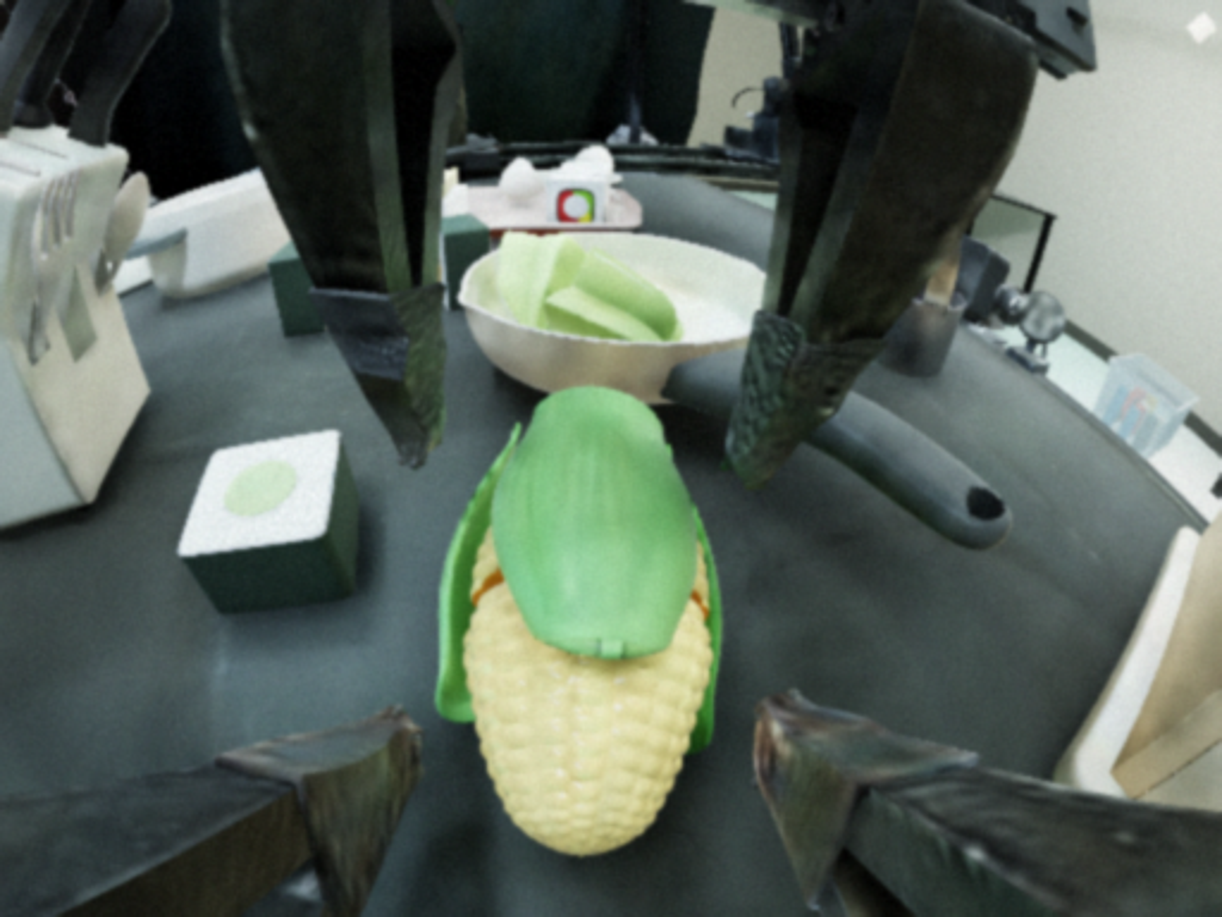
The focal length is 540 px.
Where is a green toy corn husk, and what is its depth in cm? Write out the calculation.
Location: (571, 483)
Edges: (491, 522), (694, 522)
Size in pixels = 694 - 491 = 203 px
Physical size: about 3.1 cm
Distance = focal length * physical size / size in pixels = 540 * 3.1 / 203 = 8.2 cm
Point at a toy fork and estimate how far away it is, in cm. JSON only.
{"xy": [63, 249], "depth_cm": 8.2}
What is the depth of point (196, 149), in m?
0.52
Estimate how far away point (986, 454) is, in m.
0.17
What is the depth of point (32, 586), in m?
0.09
